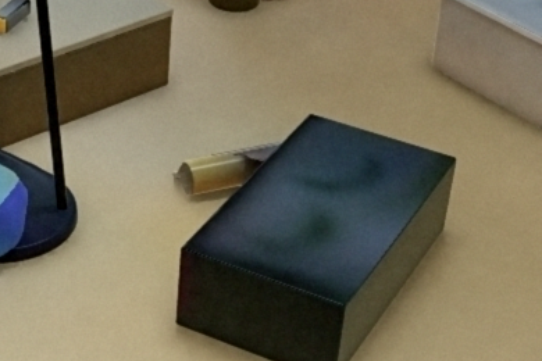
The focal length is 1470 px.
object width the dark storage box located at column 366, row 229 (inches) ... 6.1
